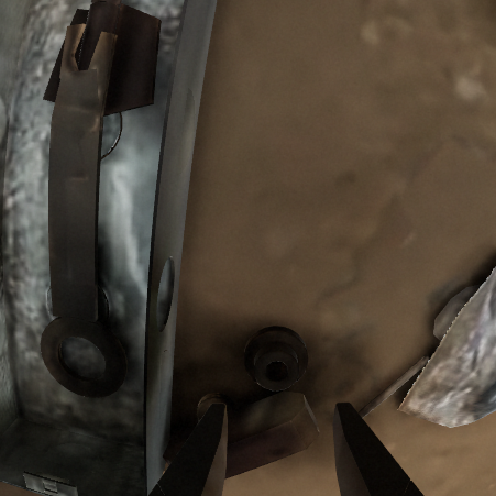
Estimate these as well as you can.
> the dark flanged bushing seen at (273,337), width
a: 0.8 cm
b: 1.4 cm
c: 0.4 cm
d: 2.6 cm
d
